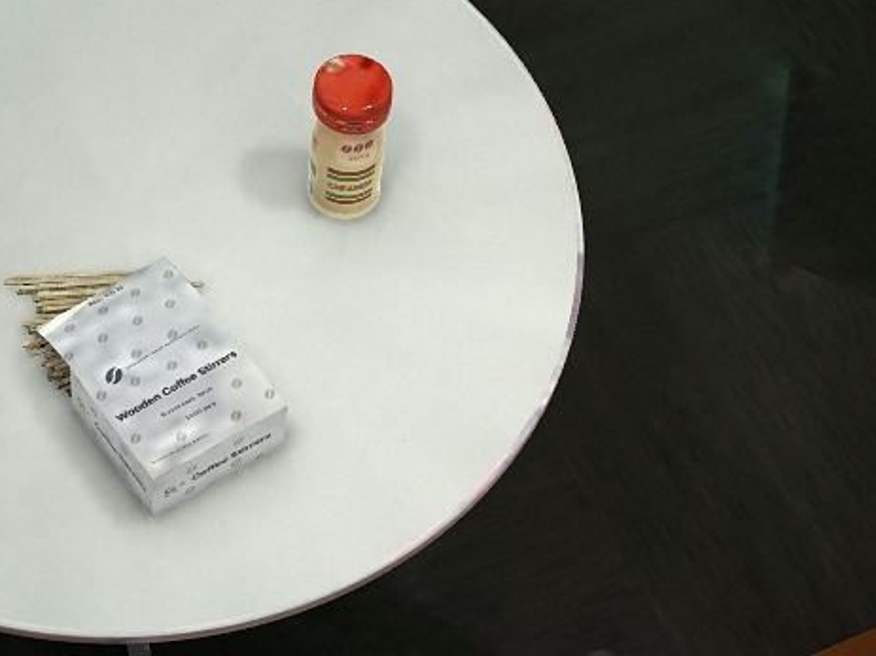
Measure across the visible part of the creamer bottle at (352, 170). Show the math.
Physical span ~ 7.1 cm
Opposite edges: (308, 166), (382, 173)
Span in pixels = sqrt((382 - 308)**2 + (173 - 166)**2) = 74 px
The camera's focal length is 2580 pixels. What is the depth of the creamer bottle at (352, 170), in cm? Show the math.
Depth = focal length * physical span / span in pixels = 2580 * 7.1 / 74 = 247.5 cm
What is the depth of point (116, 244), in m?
2.499
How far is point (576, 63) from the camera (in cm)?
363.9
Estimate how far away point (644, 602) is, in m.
3.144
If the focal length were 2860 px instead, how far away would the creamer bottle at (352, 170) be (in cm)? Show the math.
Depth = focal length * physical span / span in pixels = 2860 * 7.1 / 74 = 274.4 cm
